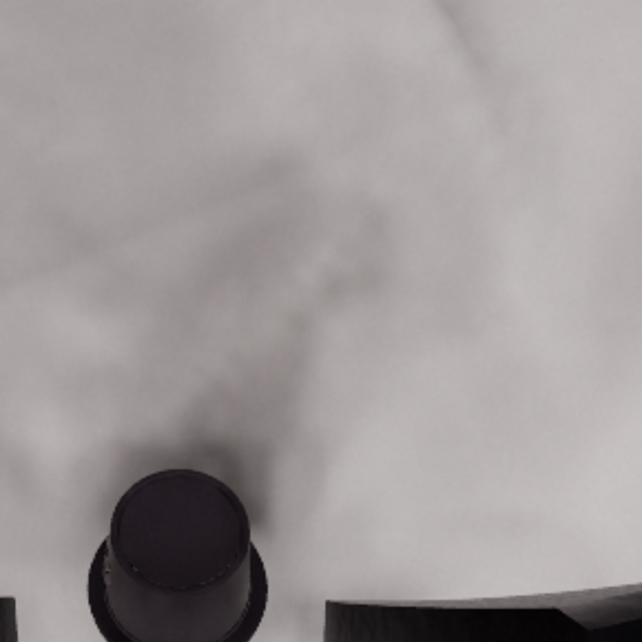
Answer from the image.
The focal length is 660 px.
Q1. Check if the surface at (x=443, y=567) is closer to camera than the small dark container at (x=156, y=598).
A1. no

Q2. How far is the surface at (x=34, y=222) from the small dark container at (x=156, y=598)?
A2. It comes to 7.8 centimeters.

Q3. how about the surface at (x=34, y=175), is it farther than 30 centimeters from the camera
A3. no

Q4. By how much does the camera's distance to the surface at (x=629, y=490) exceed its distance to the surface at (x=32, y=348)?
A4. 3.3 centimeters more distance.

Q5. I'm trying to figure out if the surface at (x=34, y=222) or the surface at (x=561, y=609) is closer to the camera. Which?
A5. The surface at (x=561, y=609) is the nearer one.

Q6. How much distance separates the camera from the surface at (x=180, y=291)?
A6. About 13.4 centimeters.

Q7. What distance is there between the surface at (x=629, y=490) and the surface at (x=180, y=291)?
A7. I get 12.9 centimeters.

